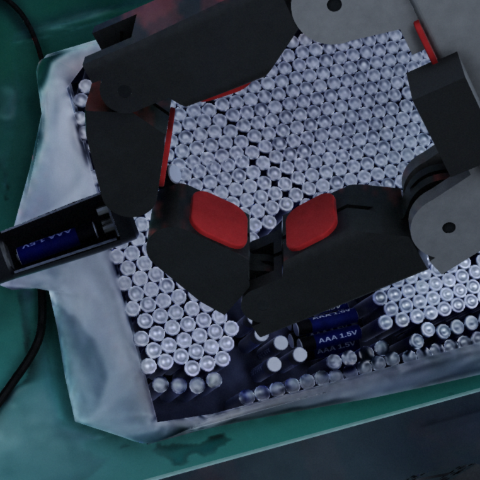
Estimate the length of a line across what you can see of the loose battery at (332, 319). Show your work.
Physical size ≈ 4.5 cm
Endpoints: (293, 329), (357, 314)
Size in pixels = √((357 − 293)² + (329 − 314)²) = 66 px
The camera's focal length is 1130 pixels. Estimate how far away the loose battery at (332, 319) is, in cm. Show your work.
Depth = focal length × physical size ÷ size in pixels = 1130 × 4.5 ÷ 66 = 77.0 cm
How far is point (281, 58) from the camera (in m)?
0.763
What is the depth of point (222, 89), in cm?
47.3
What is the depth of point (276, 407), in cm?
70.2
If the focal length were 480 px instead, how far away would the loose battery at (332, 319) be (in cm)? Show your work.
Depth = focal length × physical size ÷ size in pixels = 480 × 4.5 ÷ 66 = 32.7 cm
